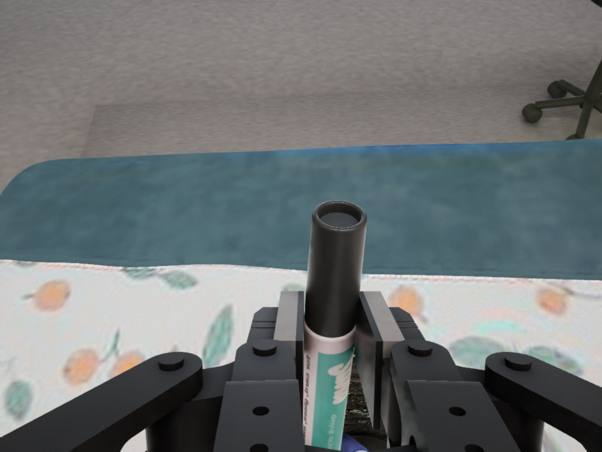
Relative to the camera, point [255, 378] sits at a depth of 95 mm.
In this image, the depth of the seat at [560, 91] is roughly 1776 mm.
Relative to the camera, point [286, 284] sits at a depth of 354 mm.
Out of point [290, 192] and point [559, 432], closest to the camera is point [559, 432].
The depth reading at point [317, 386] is 157 mm.
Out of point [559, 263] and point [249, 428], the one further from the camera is point [559, 263].
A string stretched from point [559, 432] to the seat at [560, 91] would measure 1771 mm.
